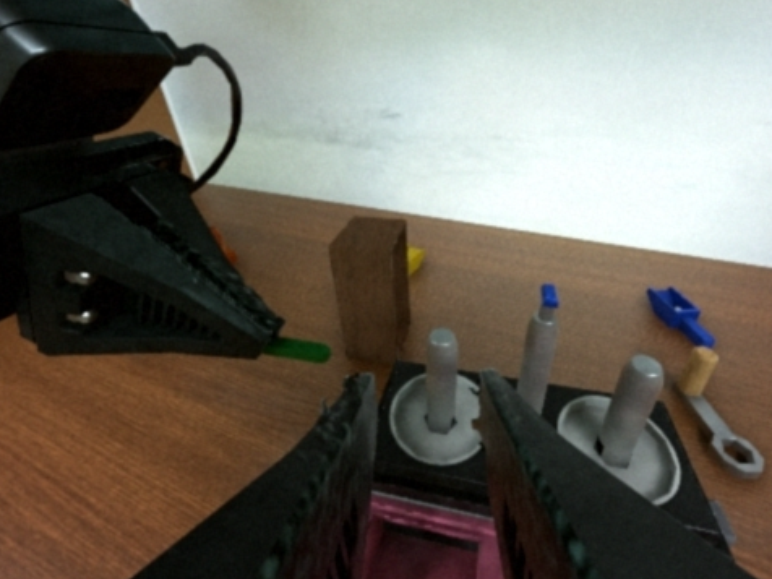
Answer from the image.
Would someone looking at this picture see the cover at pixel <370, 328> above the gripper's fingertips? Yes.
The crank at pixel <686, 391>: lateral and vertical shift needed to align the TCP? Right: 21.4 centimetres / down: 14.6 centimetres.
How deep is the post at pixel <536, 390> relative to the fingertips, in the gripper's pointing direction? 2.1 centimetres.
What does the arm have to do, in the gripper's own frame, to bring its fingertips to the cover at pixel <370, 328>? Left: 5.0 centimetres / down: 11.1 centimetres / forward: 18.8 centimetres.
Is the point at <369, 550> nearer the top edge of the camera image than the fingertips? No.
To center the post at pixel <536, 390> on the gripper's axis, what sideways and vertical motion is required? Right: 3.8 centimetres / down: 2.1 centimetres.
